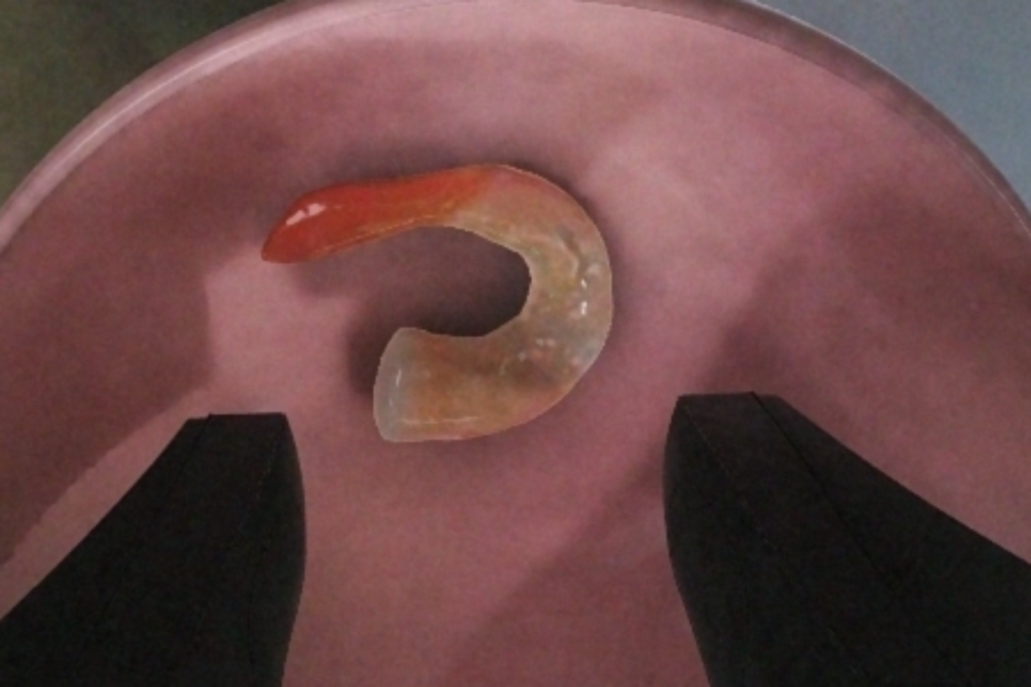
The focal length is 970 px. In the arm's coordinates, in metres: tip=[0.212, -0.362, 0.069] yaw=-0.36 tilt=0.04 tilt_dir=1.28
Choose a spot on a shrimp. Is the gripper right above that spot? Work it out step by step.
Shrimp: pixel (569, 305)
Where the gripper would land: (475, 387)
Gap right in the image ≈ 0.013 m
Gap up in the image ≈ 0.013 m
Image right, in the arm's axes = (cos(yaw), sin(yaw)) = (cos(-0.36), sin(-0.36)) = (0.936, -0.352)
Image up, in the arm's axes = (-sin(yaw), cos(yaw)) = (0.352, 0.936)
Move = gap right × image right + gap up × image up = 0.013 × (0.936, -0.352) + 0.013 × (0.352, 0.936) = (0.017, 0.008) m
New position = tip + move = (0.212, -0.362) + (0.017, 0.008) = (0.229, -0.354) m
Length of the move = √(0.017² + 0.008²) = 0.019 m
Lined up (within 0.02 m)? 0.019 < 0.02, so yes
